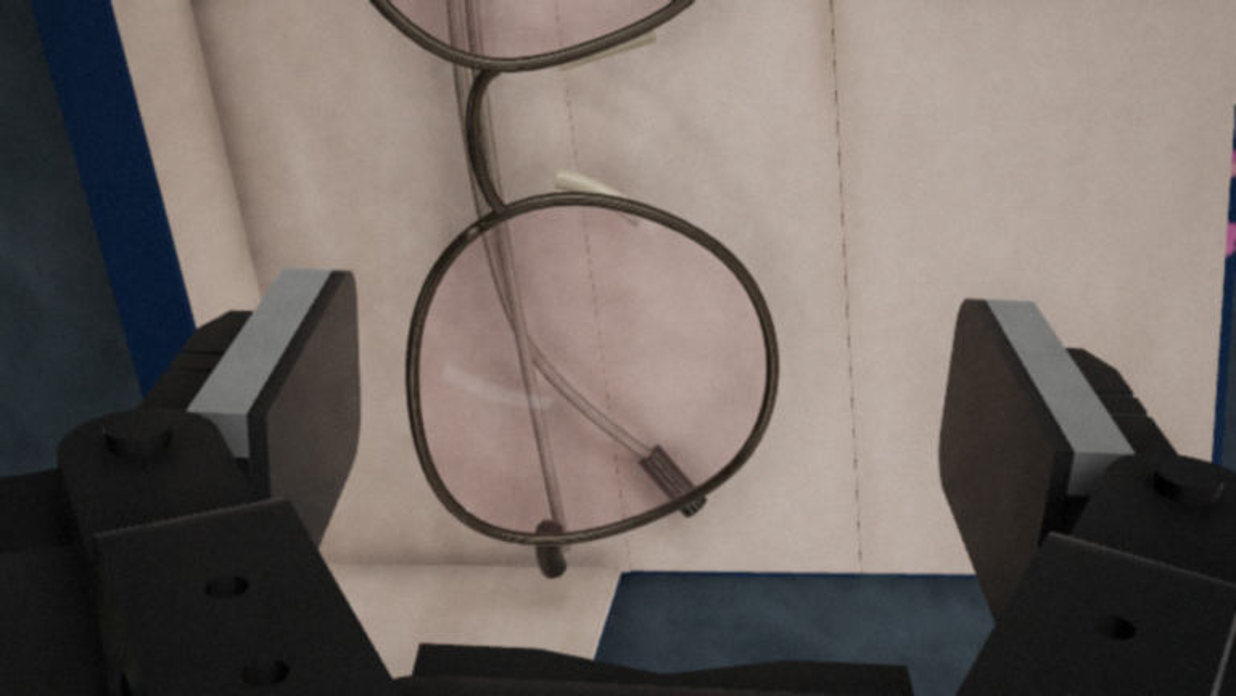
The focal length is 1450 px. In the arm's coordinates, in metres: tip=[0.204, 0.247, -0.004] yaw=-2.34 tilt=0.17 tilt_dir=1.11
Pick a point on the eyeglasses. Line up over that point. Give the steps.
Eyeglasses: pixel (588, 326)
Where the gripper would land: (719, 191)
Gap right in the image ≈ -0.014 m
Gap up in the image ≈ -0.013 m
Image right, in the arm's axes = (cos(yaw), sin(yaw)) = (cos(-2.34), sin(-2.34)) = (-0.696, -0.718)
Image up, in the arm's axes = (-sin(yaw), cos(yaw)) = (0.718, -0.696)
Move = gap right · image right + gap up · image up = -0.014 · (-0.696, -0.718) + (-0.013) · (0.718, -0.696) = (0.000, 0.019) m
New position = tip + move = (0.204, 0.247) + (0.000, 0.019) = (0.204, 0.266) m
Length of the move = √(0.000² + 0.019²) = 0.019 m
Lined up to begin with (within 0.02 m)? 0.019 < 0.02, so yes
